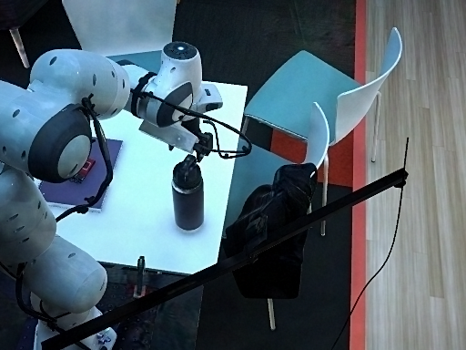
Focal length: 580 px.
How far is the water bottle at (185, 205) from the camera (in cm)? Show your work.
True size: about 8.2 cm
Endpoints: (174, 206), (203, 205)
Size in pixels = sqrt((203 - 174)^2 + (206 - 205)^2) = 29 px
Depth = focal length * true size / size in pixels = 580 * 8.2 / 29 = 164.0 cm
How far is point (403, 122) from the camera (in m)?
3.00
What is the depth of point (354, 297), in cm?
238.4
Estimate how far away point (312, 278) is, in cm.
243.6
